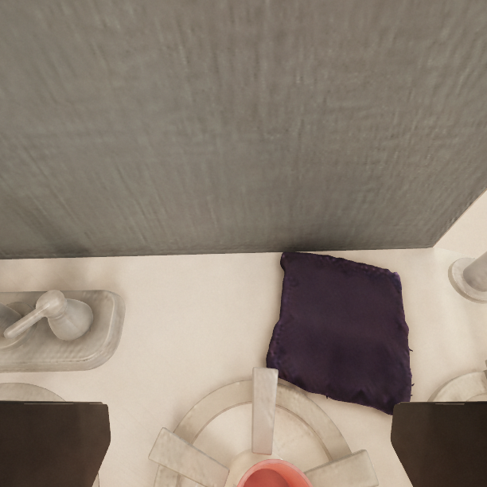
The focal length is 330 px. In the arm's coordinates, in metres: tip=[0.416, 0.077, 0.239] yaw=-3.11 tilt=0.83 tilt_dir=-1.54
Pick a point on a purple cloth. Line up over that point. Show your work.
Purple cloth: at (352, 313)
Where the gripper would land: (242, 436)
Error right in the image ≈ 0.089 m
Error up in the image ≈ 0.081 m
Image right, in the arm's axes = (cos(yaw), sin(yaw)) = (cos(-3.11), sin(-3.11)) = (-1.000, -0.032)
Image up, in the arm's axes = (-sin(yaw), cos(yaw)) = (0.032, -1.000)
Move = error right × image right + error up × image up = 0.089 × (-1.000, -0.032) + 0.081 × (0.032, -1.000) = (-0.086, -0.084) m
New position = tip + move = (0.416, 0.077) + (-0.086, -0.084) = (0.330, -0.007) m
Length of the move = √((-0.086)² + (-0.084)²) = 0.120 m
Lined up to begin with (within 0.02 m)? 0.120 ≥ 0.02, so no
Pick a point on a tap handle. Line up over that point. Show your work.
Tap handle: at (66, 322)
Where the gripper would land: (242, 436)
Error right in the image ≈ -0.124 m
Error up in the image ≈ 0.065 m
Image right, in the arm's axes = (cos(yaw), sin(yaw)) = (cos(-3.11), sin(-3.11)) = (-1.000, -0.032)
Image up, in the arm's axes = (-sin(yaw), cos(yaw)) = (0.032, -1.000)
Move = error right × image right + error up × image up = -0.124 × (-1.000, -0.032) + 0.065 × (0.032, -1.000) = (0.126, -0.061) m
New position = tip + move = (0.416, 0.077) + (0.126, -0.061) = (0.542, 0.016) m
Length of the move = √(0.126² + (-0.061)²) = 0.140 m
Lined up to begin with (within 0.02 m)? 0.140 ≥ 0.02, so no
